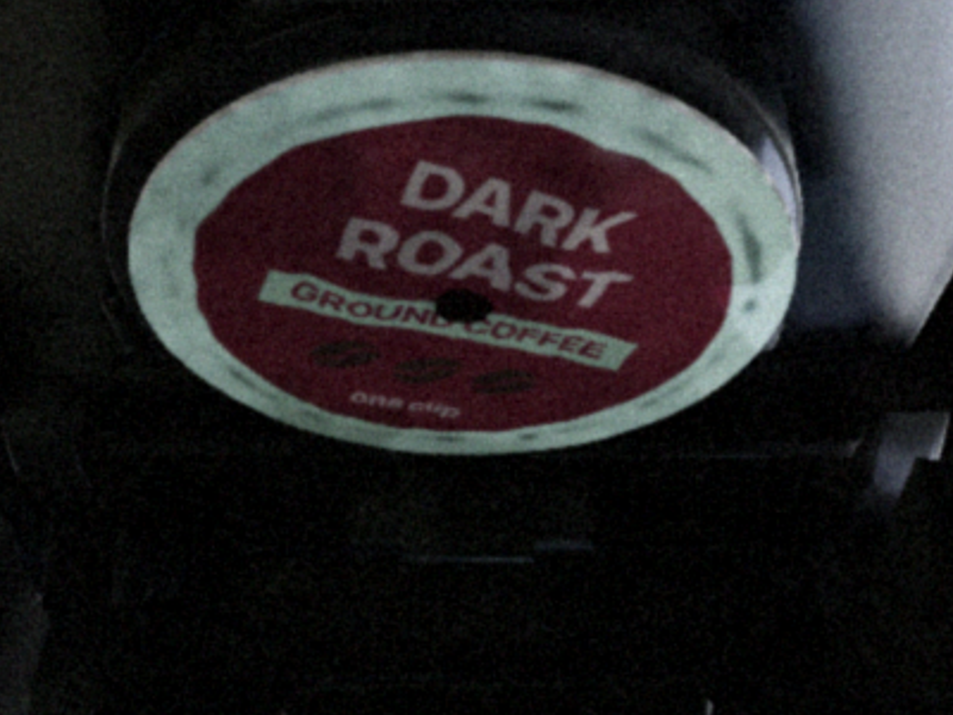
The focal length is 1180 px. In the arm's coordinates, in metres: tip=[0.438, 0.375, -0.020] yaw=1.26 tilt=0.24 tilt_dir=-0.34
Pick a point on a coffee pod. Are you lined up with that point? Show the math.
Coffee pod: at (410, 249)
Spot straight below the gripper: (447, 363)
Offset right in the picture ≈ -0.003 m
Offset up in the picture ≈ 0.016 m
Picture right, in the arm's axes = (cos(yaw), sin(yaw)) = (cos(1.26), sin(1.26)) = (0.306, 0.952)
Picture up, in the arm's axes = (-sin(yaw), cos(yaw)) = (-0.952, 0.306)
Move = offset right · picture right + offset up · picture up = -0.003 · (0.306, 0.952) + 0.016 · (-0.952, 0.306) = (-0.016, 0.002) m
Goal = tip + move = (0.438, 0.375) + (-0.016, 0.002) = (0.422, 0.377) m
Length of the move = √((-0.016)² + 0.002²) = 0.016 m
Lined up (within 0.02 m)? 0.016 < 0.02, so yes
